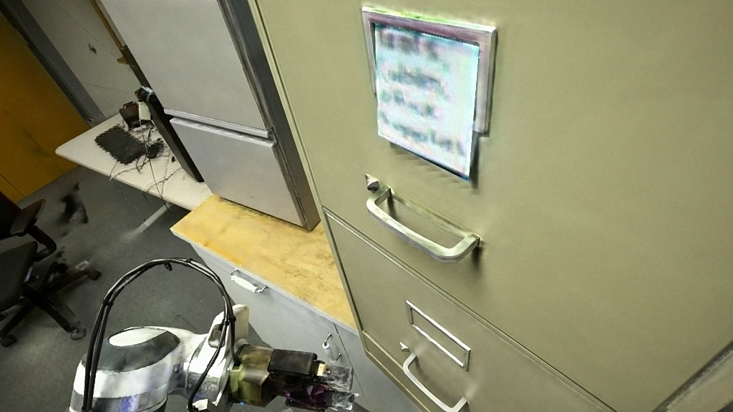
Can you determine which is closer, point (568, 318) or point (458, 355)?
point (568, 318)

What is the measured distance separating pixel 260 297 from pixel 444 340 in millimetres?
896

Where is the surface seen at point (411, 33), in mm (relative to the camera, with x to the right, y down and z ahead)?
(24, -92, 194)

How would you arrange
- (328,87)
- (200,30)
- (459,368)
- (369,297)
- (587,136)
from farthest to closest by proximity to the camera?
(200,30), (369,297), (459,368), (328,87), (587,136)

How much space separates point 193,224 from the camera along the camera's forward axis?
115.1 centimetres

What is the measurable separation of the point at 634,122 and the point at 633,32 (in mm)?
34

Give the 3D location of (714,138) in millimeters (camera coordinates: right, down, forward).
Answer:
(120, -23, 125)

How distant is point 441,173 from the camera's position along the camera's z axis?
0.804 ft

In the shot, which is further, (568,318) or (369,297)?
(369,297)

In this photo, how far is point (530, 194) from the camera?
0.199 meters

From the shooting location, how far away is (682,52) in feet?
0.391

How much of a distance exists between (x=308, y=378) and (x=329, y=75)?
36.9 centimetres

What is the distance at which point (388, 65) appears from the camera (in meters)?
0.219

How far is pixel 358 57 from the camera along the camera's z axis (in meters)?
0.241

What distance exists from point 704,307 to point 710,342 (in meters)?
0.022

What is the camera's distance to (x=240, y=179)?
1.010 meters

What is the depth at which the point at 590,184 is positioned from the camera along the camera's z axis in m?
0.170
